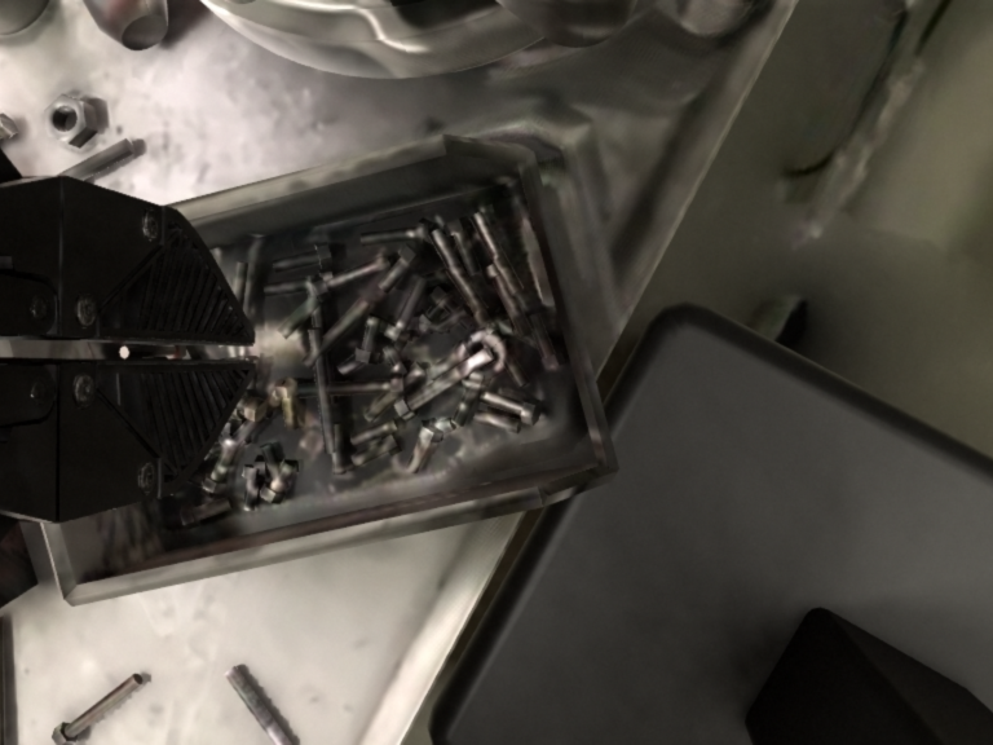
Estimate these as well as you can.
Prompt: What's the approach-axis offset to the screw at pixel (406, 404) from the fingertips?
Response: 6.7 centimetres.

Prompt: how much do we shift the wrist sideways to center the fingers on the screw at pixel (406, 404)
Response: 3.4 centimetres to the right.

Prompt: Teleop check: in the wrist view, should I jog up or down to line up with the screw at pixel (406, 404), and how far?
Response: 1.5 centimetres down.

